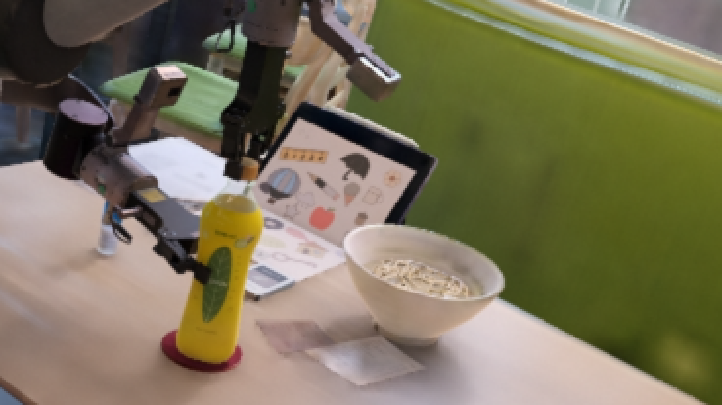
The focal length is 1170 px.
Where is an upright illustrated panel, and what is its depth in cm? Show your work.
Location: (317, 186)
Opposite edges: (308, 230), (352, 142)
Apparent span = √((352 - 308)² + (230 - 142)²) = 98 px
Actual span ≈ 15.1 cm
Depth = focal length · actual span / apparent span = 1170 · 15.1 / 98 = 180.3 cm
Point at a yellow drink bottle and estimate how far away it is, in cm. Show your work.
Location: (227, 249)
Opposite edges: (203, 361), (240, 180)
Apparent span = √((240 - 203)² + (361 - 180)²) = 185 px
Actual span ≈ 21.0 cm
Depth = focal length · actual span / apparent span = 1170 · 21.0 / 185 = 132.8 cm
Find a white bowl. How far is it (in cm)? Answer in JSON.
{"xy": [447, 276], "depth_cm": 151.4}
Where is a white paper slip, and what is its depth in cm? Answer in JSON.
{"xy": [372, 355], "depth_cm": 140.3}
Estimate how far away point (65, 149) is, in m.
1.36
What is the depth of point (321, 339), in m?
1.41
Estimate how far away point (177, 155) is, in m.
1.86
